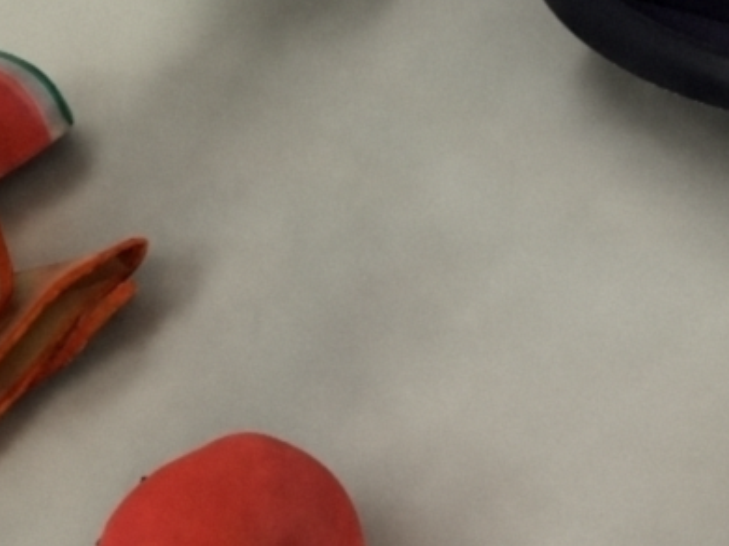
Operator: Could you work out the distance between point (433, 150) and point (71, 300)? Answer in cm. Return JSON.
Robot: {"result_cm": 11.1}
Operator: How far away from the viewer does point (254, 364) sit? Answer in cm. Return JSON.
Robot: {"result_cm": 30.6}
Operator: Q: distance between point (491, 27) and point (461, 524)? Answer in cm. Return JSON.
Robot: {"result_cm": 16.5}
